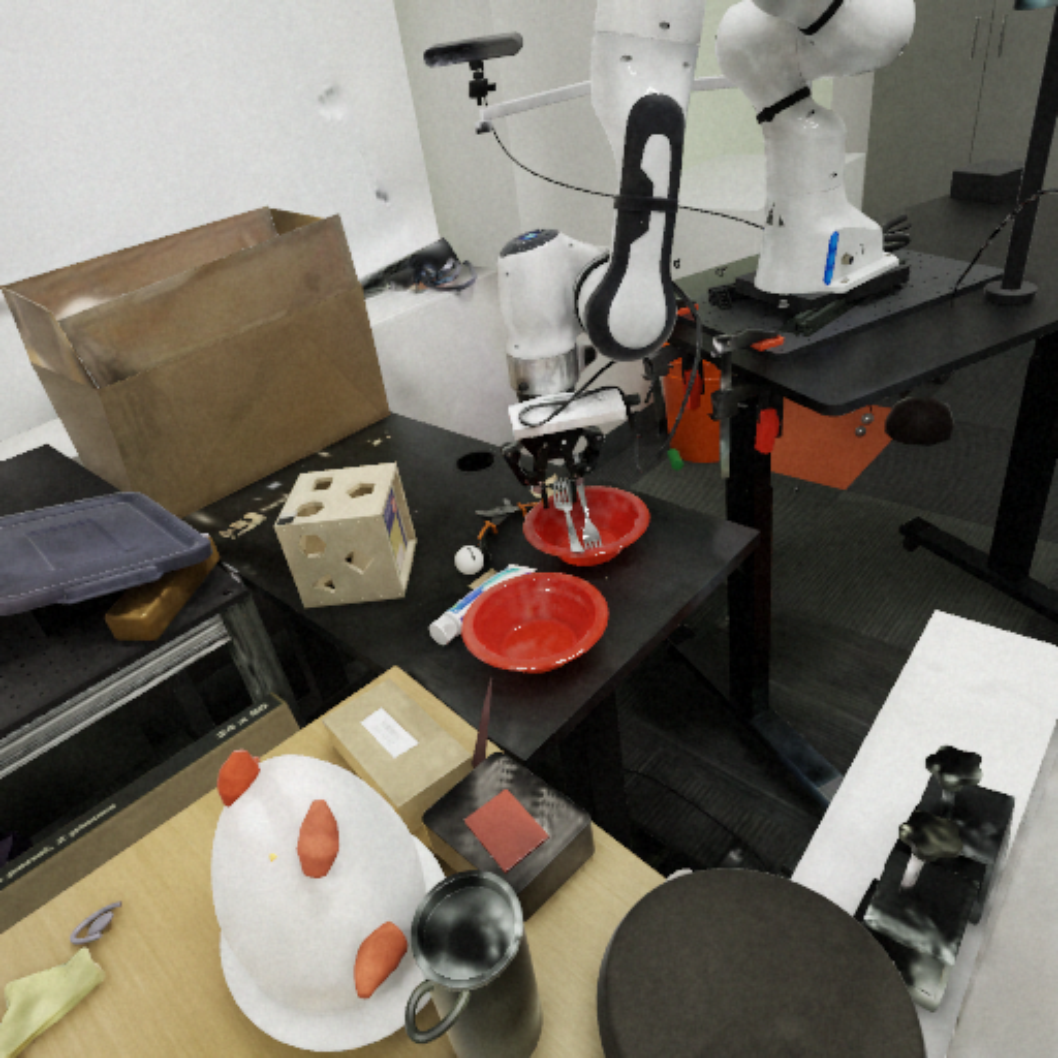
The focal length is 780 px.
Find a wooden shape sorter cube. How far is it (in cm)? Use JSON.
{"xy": [379, 515], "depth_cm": 101.4}
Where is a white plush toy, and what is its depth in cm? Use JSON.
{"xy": [296, 864], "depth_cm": 51.4}
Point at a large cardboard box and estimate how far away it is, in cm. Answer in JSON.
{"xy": [277, 354], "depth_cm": 137.7}
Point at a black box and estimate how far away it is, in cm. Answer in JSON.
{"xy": [536, 837], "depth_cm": 66.2}
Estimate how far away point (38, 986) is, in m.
0.655
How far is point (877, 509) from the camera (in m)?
2.372
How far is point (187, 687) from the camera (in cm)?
187.8
